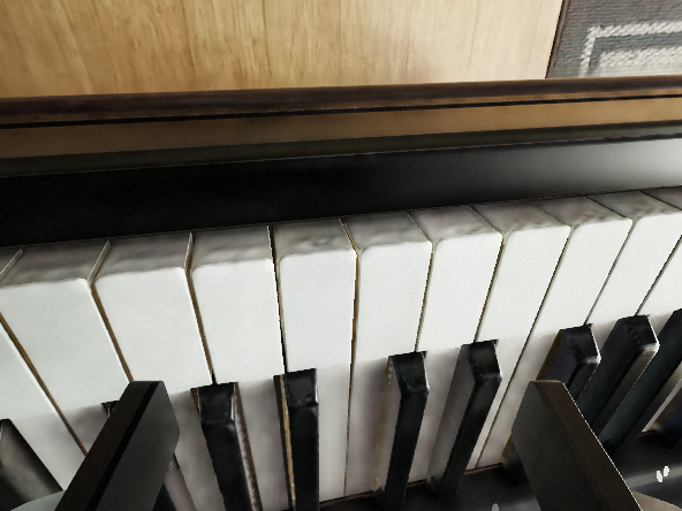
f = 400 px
Of the point at x=101, y=307 and the white piano key at x=648, y=246, the shallower in depth is the point at x=101, y=307.
Judging by eye, the point at x=298, y=468 is 0.16 m from the camera.
The point at x=379, y=94 has a depth from the camera of 0.17 m.
Of the point at x=310, y=401 and the point at x=95, y=443, the one nearer the lens is the point at x=95, y=443.
